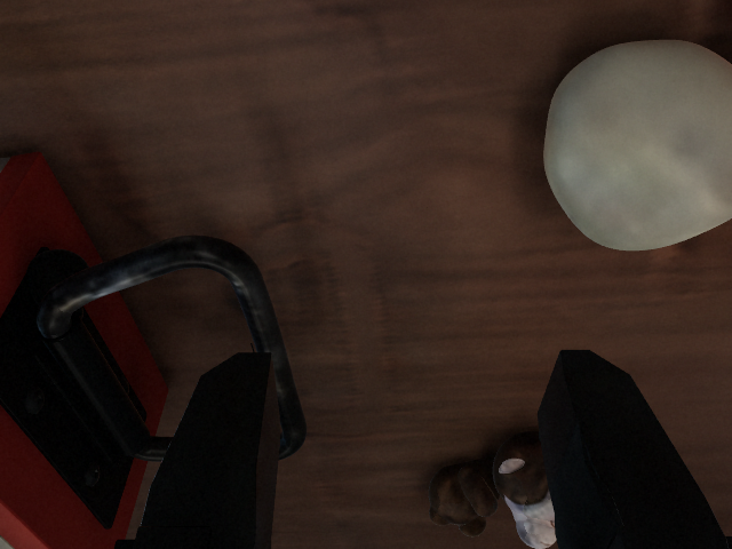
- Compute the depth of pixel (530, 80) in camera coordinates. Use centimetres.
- 17.8 centimetres
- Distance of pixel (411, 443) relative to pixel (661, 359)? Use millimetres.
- 110 millimetres
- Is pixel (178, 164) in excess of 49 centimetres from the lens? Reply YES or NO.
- NO
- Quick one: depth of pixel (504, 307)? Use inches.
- 9.4 inches
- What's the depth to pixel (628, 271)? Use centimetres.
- 22.4 centimetres
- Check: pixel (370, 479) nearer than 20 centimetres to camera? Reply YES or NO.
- NO
